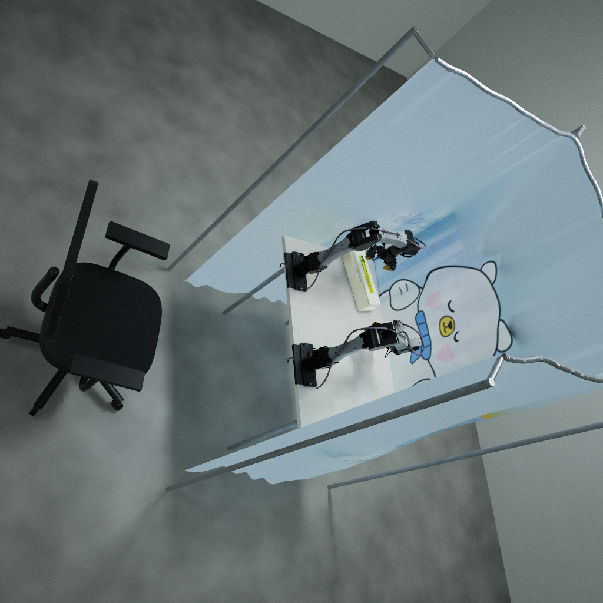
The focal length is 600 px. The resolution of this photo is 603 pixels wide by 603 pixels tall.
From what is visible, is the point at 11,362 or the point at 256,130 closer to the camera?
the point at 11,362

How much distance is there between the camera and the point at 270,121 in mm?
4271

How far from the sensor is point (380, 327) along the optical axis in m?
2.420

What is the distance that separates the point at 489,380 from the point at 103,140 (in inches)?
106.73

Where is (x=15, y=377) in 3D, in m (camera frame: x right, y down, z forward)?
(-1.258, 0.333, 2.655)

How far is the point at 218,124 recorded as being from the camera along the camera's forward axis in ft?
12.988

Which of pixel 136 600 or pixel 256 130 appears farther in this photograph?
pixel 256 130

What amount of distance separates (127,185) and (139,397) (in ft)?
3.964

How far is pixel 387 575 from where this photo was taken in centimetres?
341.9

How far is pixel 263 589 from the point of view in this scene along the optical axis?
2.959 metres

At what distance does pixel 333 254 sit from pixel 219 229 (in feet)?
3.836

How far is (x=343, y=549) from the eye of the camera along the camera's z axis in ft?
10.858

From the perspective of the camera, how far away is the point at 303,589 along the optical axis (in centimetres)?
308.4

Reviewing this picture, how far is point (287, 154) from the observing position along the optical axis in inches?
96.23

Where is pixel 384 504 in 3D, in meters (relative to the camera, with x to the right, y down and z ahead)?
(0.493, 1.208, 3.594)

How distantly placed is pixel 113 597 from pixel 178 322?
1.335m

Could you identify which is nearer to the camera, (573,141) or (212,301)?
(573,141)
